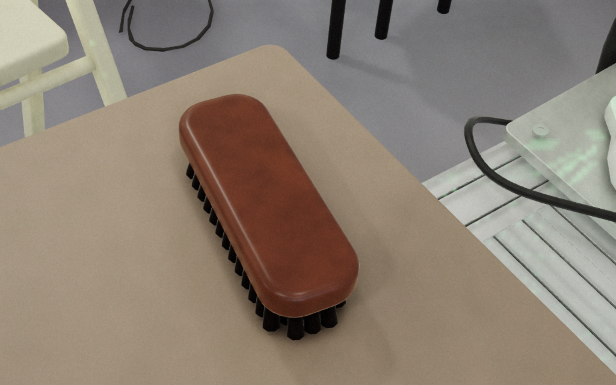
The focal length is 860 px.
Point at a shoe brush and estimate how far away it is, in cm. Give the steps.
Location: (270, 192)
Endpoints: (212, 98), (328, 327)
Apparent size = sqrt((328 - 212)**2 + (327 - 98)**2) = 257 px
Actual size ~ 13.8 cm
Distance from the camera = focal length * actual size / apparent size = 860 * 13.8 / 257 = 46.2 cm
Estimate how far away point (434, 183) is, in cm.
66.6
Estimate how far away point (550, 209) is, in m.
0.659
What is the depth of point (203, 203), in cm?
46.8
